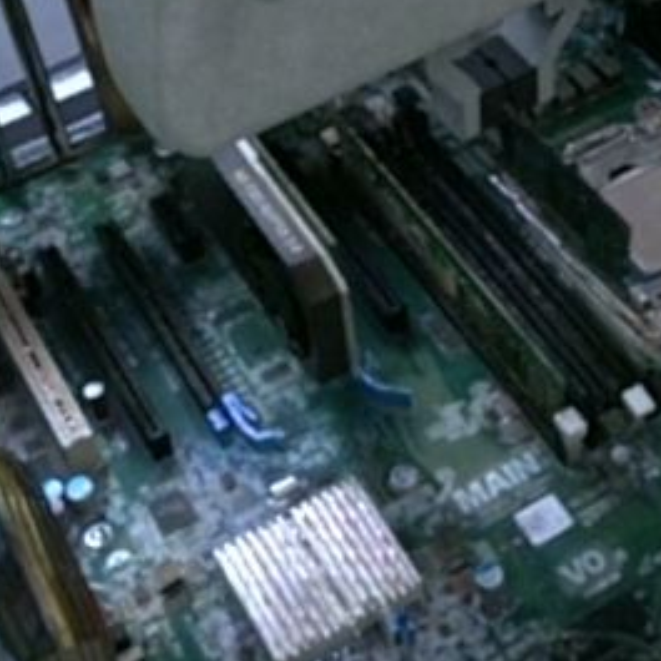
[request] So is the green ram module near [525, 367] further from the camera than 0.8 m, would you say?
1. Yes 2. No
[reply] 2.
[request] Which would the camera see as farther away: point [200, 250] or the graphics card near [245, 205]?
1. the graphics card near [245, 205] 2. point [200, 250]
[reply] 2.
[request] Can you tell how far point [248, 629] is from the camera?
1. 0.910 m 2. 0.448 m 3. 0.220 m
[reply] 2.
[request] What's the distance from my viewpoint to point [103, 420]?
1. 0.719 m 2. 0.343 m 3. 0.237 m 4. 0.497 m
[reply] 4.
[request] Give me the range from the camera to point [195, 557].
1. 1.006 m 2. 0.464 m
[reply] 2.
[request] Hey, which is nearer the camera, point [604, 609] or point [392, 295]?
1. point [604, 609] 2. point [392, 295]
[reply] 1.
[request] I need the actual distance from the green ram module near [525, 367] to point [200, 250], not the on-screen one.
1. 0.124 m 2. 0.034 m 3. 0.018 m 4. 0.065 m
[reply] 1.
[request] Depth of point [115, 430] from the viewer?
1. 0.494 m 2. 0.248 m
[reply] 1.
